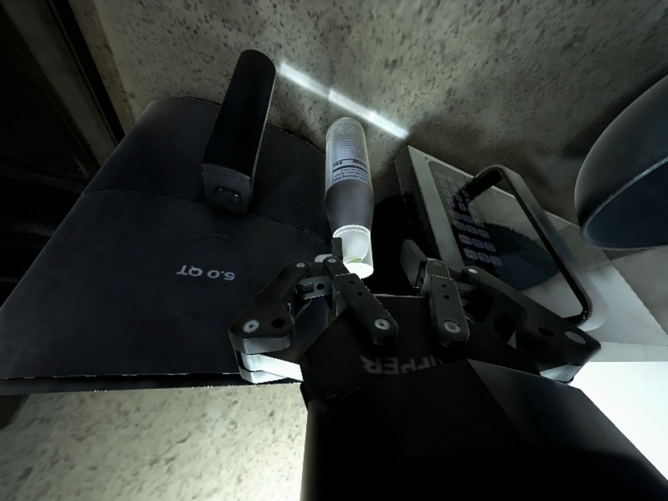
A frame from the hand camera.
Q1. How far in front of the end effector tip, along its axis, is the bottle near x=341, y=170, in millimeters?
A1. approx. 68mm

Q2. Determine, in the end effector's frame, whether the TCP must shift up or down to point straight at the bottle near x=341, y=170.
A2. up

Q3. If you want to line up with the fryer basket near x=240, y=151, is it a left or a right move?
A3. left

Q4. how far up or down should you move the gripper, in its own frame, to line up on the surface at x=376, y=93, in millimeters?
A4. up by 134mm

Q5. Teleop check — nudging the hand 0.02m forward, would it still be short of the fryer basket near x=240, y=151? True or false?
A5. false

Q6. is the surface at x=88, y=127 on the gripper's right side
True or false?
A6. false

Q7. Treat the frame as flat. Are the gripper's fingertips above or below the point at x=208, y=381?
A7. above

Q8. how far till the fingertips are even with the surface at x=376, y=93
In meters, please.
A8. approx. 0.143m

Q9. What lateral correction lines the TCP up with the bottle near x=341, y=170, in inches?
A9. left by 0.9in

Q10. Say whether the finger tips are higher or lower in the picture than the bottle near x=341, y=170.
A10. lower

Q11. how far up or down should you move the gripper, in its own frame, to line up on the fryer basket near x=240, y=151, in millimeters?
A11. up by 73mm

